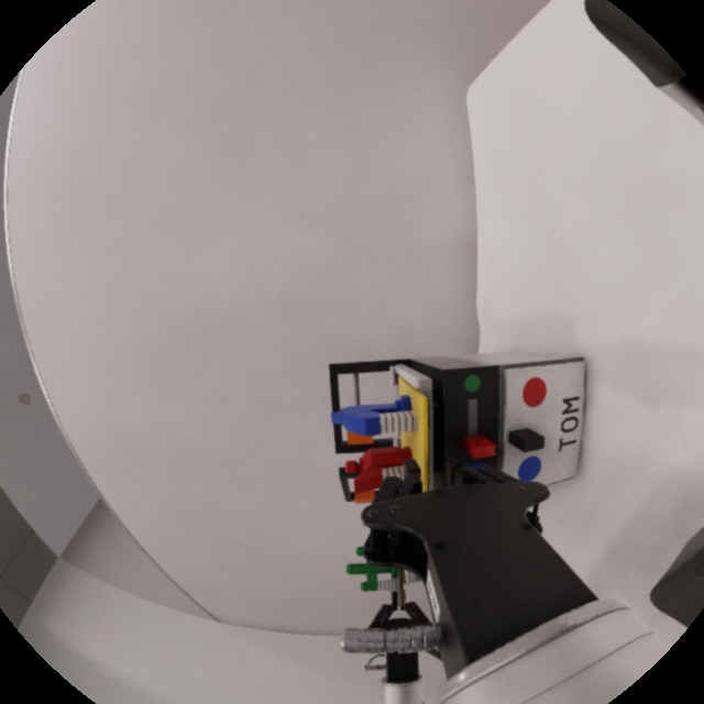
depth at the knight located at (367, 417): 0.224 meters
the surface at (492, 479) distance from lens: 0.139 meters
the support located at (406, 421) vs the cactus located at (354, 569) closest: The support
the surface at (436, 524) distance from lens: 0.102 meters
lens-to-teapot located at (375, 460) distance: 0.247 meters
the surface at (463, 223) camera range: 0.451 meters
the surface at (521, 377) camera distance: 0.223 meters
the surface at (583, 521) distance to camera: 0.202 meters
